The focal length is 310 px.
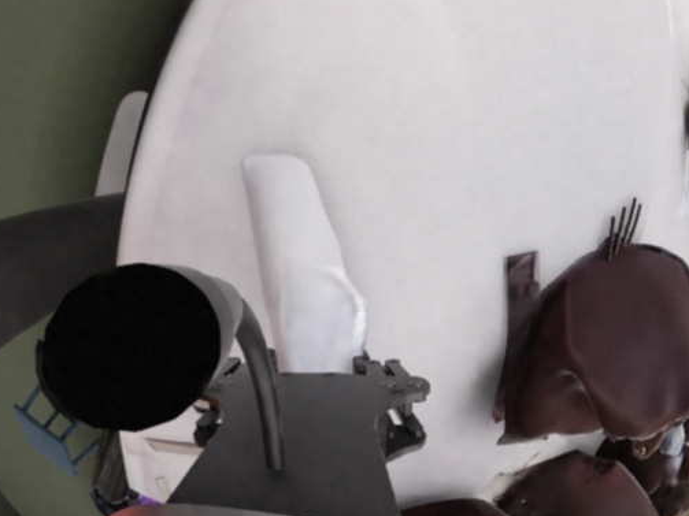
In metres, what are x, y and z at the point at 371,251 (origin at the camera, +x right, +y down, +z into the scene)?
(0.018, -0.004, 0.201)

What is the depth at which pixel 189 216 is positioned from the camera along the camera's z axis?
0.189 meters

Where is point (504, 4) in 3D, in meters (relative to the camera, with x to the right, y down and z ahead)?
(0.119, -0.180, 0.152)

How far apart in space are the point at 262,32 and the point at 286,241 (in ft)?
0.445

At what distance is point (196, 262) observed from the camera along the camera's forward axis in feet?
0.649

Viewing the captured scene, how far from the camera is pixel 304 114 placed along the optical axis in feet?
0.571

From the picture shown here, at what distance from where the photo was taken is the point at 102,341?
0.015 m

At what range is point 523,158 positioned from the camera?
18.6cm

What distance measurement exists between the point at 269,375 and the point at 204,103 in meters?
0.183

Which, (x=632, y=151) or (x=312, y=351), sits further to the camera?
(x=632, y=151)

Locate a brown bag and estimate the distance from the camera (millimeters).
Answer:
[582,360], 160 millimeters

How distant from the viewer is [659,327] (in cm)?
15.2

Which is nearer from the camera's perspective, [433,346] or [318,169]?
[318,169]

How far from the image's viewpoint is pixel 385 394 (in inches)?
3.82

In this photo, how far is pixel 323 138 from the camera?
7.05 inches

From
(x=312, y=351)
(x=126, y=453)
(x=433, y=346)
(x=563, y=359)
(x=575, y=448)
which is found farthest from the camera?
(x=575, y=448)

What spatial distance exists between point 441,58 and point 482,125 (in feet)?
0.168

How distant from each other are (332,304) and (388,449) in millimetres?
78
